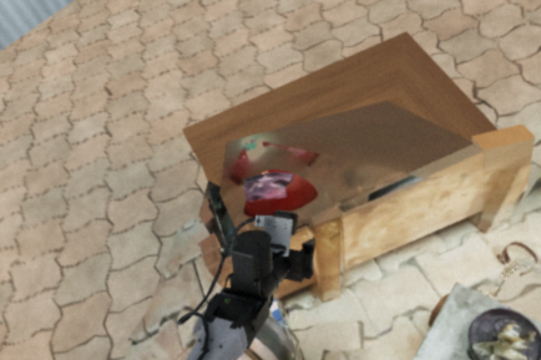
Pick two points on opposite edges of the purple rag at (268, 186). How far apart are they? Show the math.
True size ~ 12.0 cm
Opposite edges: (243, 191), (290, 182)
Apparent size = sqrt((290 - 243)**2 + (191 - 182)**2) = 48 px
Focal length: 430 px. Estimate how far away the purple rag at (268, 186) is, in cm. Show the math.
Depth = focal length * true size / apparent size = 430 * 12.0 / 48 = 107.5 cm
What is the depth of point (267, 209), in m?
1.059
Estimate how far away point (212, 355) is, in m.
0.577
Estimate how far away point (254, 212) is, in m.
1.064
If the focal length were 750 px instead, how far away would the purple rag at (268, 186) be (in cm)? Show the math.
Depth = focal length * true size / apparent size = 750 * 12.0 / 48 = 187.5 cm
